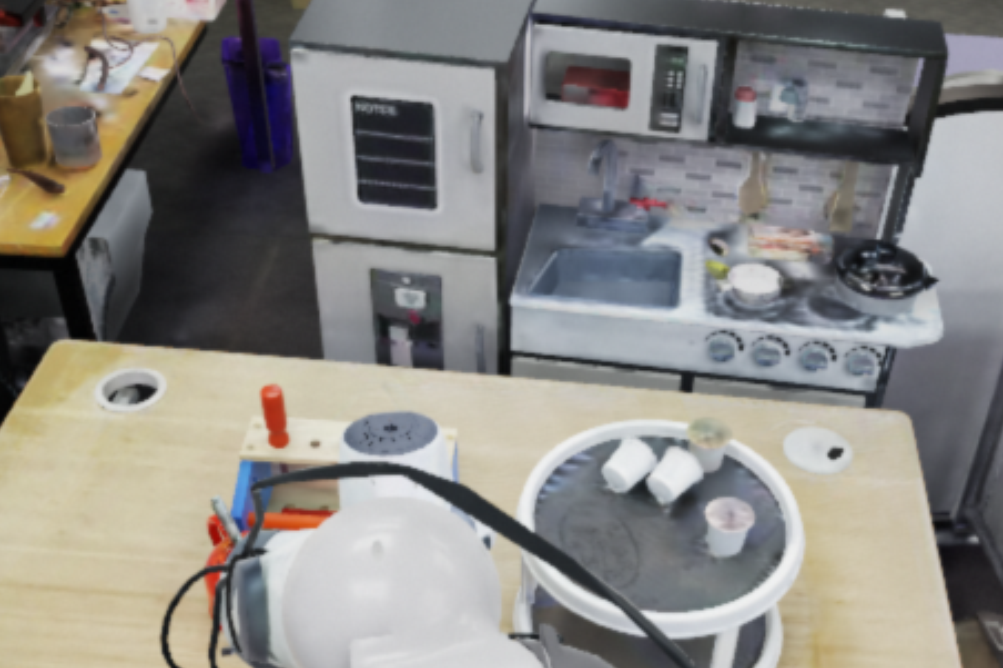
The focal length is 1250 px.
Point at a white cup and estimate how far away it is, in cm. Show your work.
Location: (728, 540)
Edge pixels: (730, 497), (730, 554)
Size in pixels = 554 − 497 = 57 px
Physical size ≈ 5.9 cm
Depth = focal length × physical size ÷ size in pixels = 1250 × 5.9 ÷ 57 = 129.4 cm
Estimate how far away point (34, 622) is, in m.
1.406
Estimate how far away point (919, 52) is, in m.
1.753
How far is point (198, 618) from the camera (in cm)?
142.4
